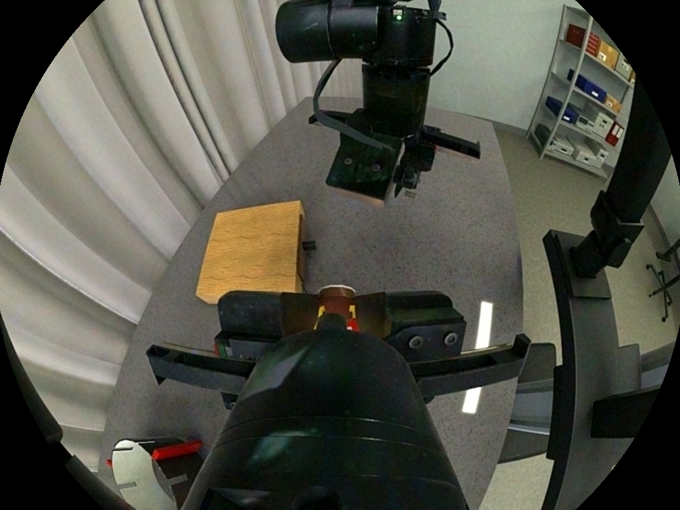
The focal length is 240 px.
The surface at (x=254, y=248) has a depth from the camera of 40 cm.
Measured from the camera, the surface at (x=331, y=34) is 11 cm away.
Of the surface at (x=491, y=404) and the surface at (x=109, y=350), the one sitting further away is the surface at (x=109, y=350).
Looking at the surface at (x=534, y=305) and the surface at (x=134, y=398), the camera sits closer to the surface at (x=134, y=398).
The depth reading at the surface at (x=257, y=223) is 42 cm.
